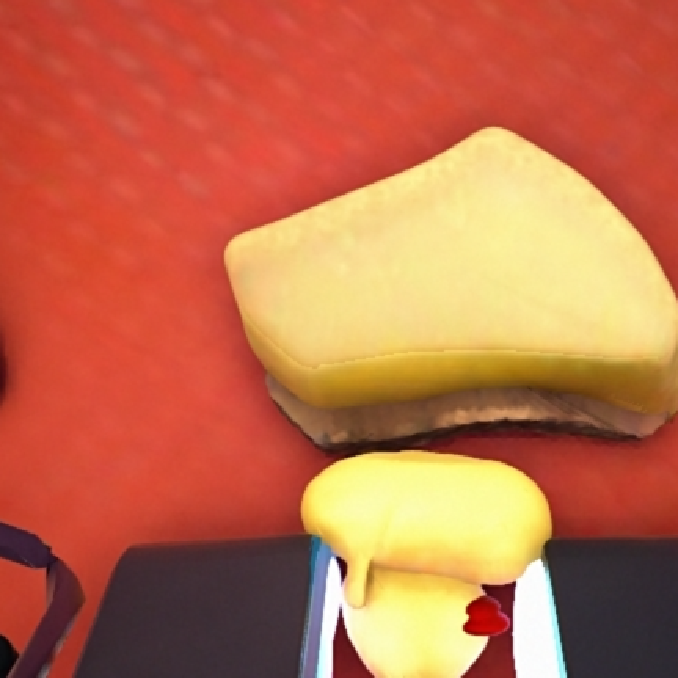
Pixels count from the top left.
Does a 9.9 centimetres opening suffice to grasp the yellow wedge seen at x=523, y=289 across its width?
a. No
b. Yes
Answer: b
